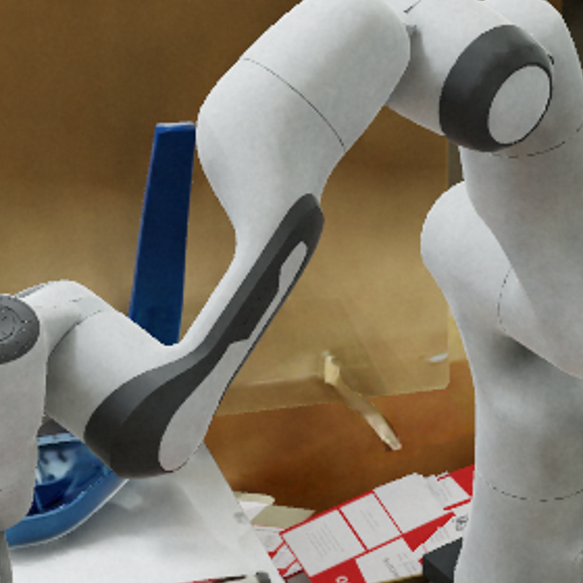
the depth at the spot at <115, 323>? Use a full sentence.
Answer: Measured from the camera, the spot at <115, 323> is 364 centimetres away.
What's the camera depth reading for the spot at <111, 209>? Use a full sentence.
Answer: The range from the camera to the spot at <111, 209> is 428 centimetres.
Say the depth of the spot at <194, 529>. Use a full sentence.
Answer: Measured from the camera, the spot at <194, 529> is 435 centimetres away.
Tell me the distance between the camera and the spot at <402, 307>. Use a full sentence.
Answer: Along the camera's viewing axis, the spot at <402, 307> is 439 centimetres out.
